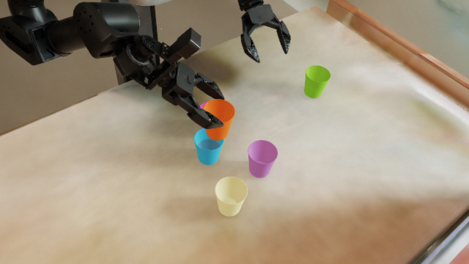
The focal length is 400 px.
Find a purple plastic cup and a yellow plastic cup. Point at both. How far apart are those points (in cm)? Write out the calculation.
Purple plastic cup: at (267, 155), depth ≈ 110.7 cm
Yellow plastic cup: at (231, 196), depth ≈ 105.0 cm
Offset in the image plane ≈ 14.3 cm
Depth offset = 110.7 − 105.0 = 5.7 cm
Distance = √(offset in the image plane² + depth offset²) = √(14.3² + 5.7²) = 15.4 cm
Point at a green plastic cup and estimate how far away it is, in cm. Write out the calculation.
Location: (312, 81)
Edge pixels: (315, 98), (318, 66)
Apparent size = √((318 − 315)² + (98 − 66)²) = 32 px
Real size ≈ 10.2 cm
Distance = focal length × real size / apparent size = 400 × 10.2 / 32 = 127.5 cm
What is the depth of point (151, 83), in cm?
88.2
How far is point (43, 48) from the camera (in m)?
0.916
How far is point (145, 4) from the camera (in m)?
1.029
